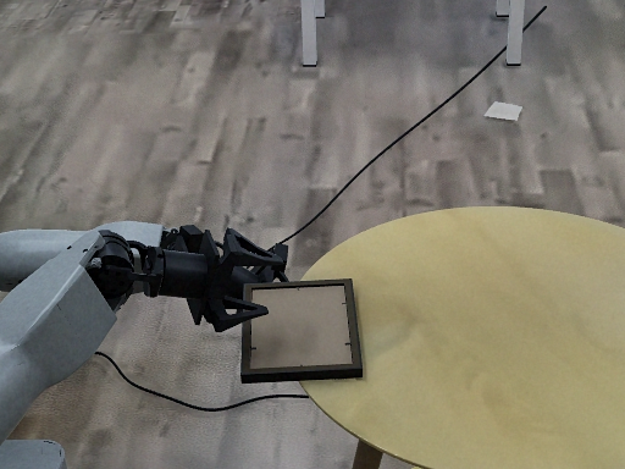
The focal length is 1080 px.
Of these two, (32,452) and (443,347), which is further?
(32,452)

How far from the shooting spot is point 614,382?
1.34m

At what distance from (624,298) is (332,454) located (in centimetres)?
95.1

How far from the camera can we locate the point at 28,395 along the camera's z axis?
1.20 meters

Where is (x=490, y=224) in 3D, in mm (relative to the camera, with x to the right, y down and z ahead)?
(275, -16, 1678)

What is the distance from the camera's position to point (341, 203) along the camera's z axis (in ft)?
10.45

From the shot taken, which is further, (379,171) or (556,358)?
(379,171)

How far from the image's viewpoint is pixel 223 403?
2.43m

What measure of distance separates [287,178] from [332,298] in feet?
6.06

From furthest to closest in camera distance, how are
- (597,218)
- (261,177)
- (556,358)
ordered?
(261,177), (597,218), (556,358)

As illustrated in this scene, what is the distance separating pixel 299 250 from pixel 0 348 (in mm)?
1810

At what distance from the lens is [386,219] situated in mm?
3099

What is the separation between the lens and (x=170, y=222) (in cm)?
312.4

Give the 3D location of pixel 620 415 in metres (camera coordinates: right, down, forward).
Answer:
(0.368, 0.216, 1.292)

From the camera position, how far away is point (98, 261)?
1.26 m

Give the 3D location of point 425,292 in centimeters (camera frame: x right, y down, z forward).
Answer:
(15.9, 8.2, 152.6)

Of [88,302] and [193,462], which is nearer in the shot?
[88,302]

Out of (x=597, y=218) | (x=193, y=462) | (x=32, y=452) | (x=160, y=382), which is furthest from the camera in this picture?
(x=597, y=218)

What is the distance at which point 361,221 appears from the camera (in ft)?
10.15

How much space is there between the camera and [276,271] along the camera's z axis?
1.85m

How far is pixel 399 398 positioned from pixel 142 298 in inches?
61.67

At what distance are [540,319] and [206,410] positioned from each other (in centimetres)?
112.6

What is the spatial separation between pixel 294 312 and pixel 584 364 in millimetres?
387
